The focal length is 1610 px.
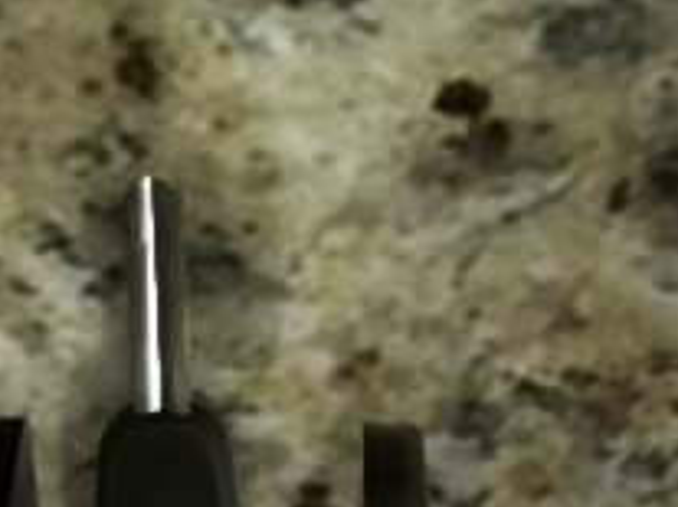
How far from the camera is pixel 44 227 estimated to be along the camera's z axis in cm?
17.8

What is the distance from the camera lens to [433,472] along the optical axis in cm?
19.6

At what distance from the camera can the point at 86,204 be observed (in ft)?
0.580

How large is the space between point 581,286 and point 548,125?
0.81 inches

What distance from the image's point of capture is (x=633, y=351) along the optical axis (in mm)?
189

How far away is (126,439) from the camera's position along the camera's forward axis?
0.183m

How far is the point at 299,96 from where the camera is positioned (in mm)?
172

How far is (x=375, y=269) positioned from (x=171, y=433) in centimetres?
2.9

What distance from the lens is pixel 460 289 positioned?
184mm

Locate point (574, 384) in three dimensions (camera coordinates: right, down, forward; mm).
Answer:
(27, 15, 191)

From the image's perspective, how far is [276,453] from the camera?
194 millimetres

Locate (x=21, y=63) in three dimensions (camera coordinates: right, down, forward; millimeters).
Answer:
(-34, -20, 168)

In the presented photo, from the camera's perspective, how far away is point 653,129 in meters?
0.175

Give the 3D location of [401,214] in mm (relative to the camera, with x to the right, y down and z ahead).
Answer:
(7, -4, 179)

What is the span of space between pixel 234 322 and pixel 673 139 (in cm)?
5.3
